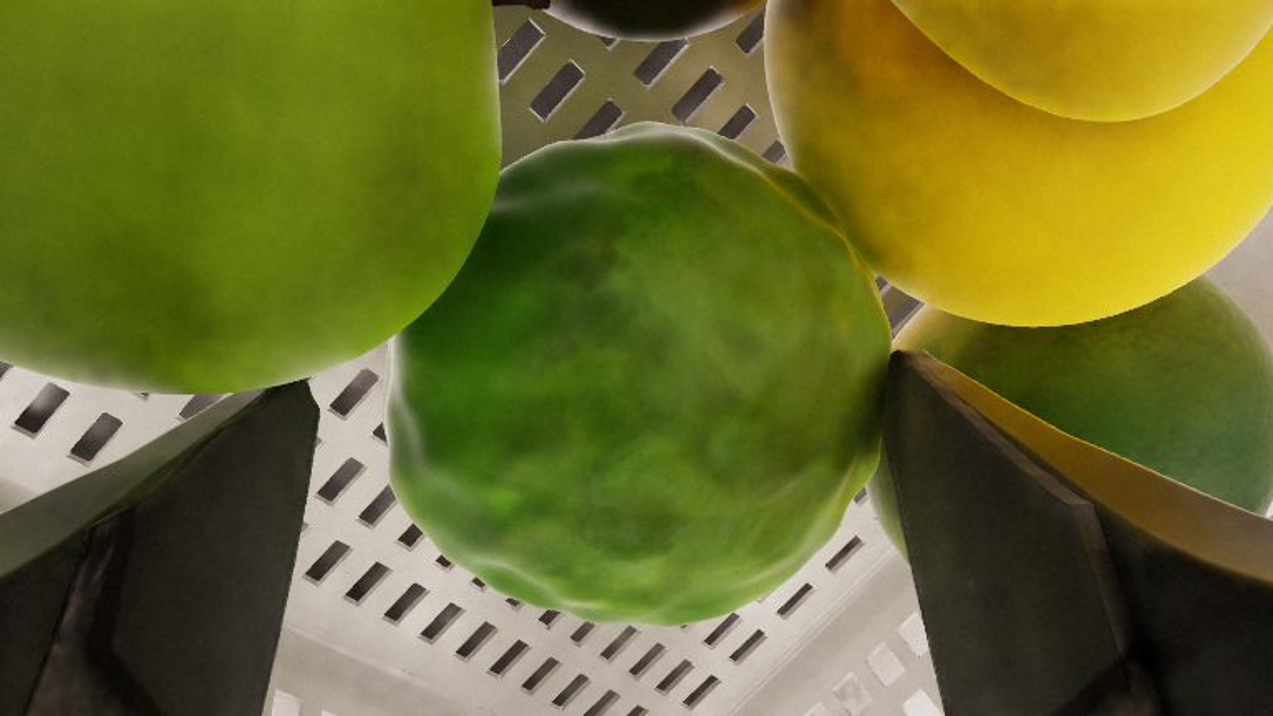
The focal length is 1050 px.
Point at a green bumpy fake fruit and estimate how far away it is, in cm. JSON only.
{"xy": [720, 367], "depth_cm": 12.9}
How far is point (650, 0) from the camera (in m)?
0.12
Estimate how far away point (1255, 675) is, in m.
0.07
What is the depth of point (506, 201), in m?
0.14
